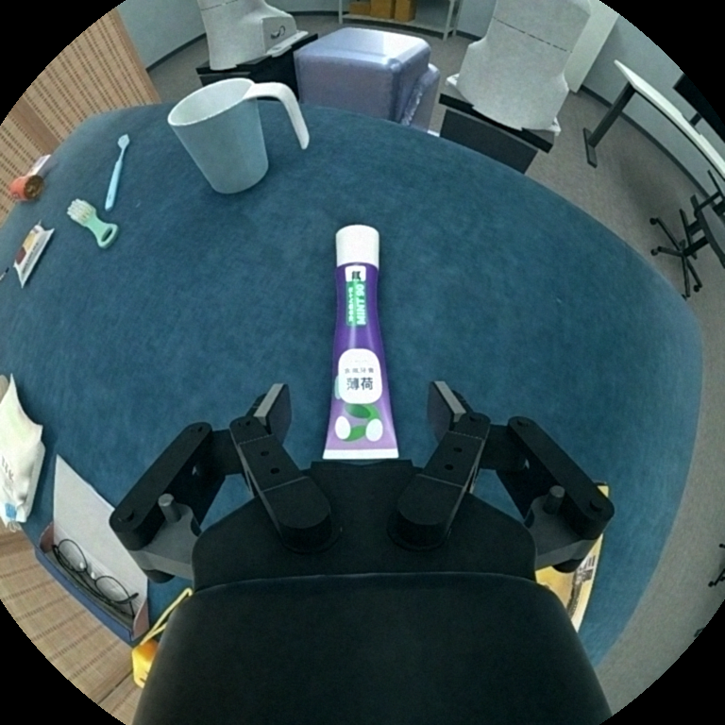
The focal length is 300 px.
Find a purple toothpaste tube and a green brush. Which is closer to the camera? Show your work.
Purple toothpaste tube: pixel (355, 368), depth ≈ 19.5 cm
Green brush: pixel (85, 210), depth ≈ 23.5 cm
Comparison: 19.5 < 23.5
Closer: purple toothpaste tube
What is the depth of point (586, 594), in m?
0.170
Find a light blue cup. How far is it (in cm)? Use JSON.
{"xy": [227, 135], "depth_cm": 17.9}
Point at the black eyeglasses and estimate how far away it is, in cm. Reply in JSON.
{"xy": [114, 588], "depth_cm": 16.0}
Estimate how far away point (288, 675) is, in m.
0.015
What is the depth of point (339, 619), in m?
0.021
